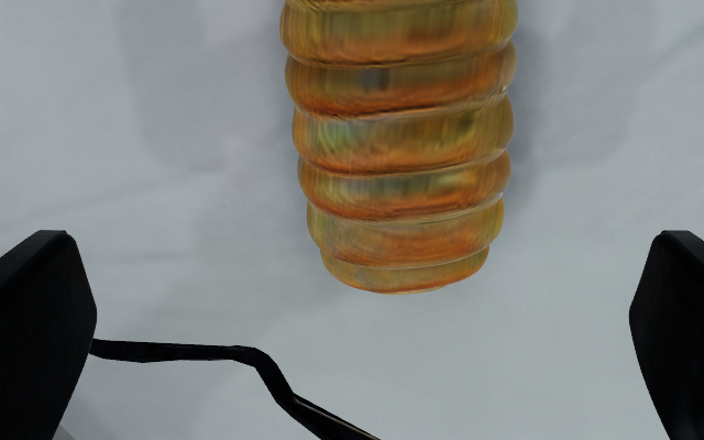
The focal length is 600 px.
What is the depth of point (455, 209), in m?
0.180
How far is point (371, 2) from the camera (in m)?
0.141
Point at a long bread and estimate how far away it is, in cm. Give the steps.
Pixel: (419, 120)
Endpoints: (296, 147), (507, 147)
Size in the image = 507 − 296 = 211 px
True size ≈ 6.1 cm
Distance = focal length × true size / size in the image = 600 × 6.1 / 211 = 17.3 cm
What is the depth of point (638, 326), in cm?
11.0
